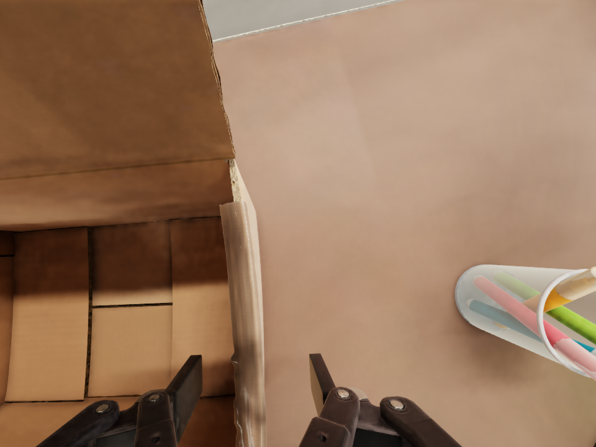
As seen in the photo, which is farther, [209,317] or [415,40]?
[415,40]

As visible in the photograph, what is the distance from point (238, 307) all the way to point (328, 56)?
37.4 centimetres

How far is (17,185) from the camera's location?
0.11 m

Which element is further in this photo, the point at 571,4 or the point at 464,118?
the point at 571,4

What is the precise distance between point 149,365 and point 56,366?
0.388ft

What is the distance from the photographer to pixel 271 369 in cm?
29.6

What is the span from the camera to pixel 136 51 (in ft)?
0.22

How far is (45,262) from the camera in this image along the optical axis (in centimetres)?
25.6

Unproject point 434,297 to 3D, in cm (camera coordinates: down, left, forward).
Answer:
(9.5, -16.5, 33.1)

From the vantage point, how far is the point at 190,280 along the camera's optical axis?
276mm

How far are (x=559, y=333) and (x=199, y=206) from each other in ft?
1.12

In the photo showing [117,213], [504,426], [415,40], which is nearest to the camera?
[117,213]

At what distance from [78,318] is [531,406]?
1.878 feet

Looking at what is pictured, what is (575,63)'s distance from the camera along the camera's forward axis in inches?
15.20

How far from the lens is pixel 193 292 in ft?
0.90

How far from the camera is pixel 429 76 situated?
361 millimetres

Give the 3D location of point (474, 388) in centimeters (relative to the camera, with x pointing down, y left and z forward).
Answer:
(20.3, -20.7, 32.6)
